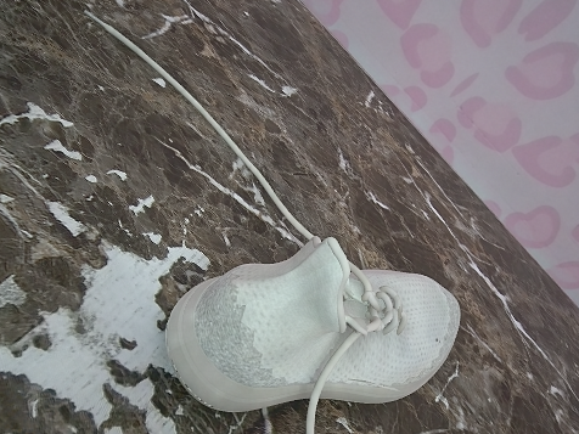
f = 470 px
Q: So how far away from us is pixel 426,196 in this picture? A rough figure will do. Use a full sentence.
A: Pixel 426,196 sits 20 inches from the camera.
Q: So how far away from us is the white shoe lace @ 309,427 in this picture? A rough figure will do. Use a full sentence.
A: The white shoe lace @ 309,427 sits 10 inches from the camera.
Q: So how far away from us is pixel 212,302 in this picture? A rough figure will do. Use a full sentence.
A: Pixel 212,302 sits 9 inches from the camera.
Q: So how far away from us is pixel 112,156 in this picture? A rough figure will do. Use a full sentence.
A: Pixel 112,156 sits 12 inches from the camera.
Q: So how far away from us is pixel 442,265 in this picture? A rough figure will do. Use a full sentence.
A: Pixel 442,265 sits 18 inches from the camera.
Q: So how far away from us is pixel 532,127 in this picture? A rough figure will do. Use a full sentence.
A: Pixel 532,127 sits 23 inches from the camera.
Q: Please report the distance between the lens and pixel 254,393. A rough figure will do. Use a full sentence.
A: The z-distance from the camera to pixel 254,393 is 9 inches.
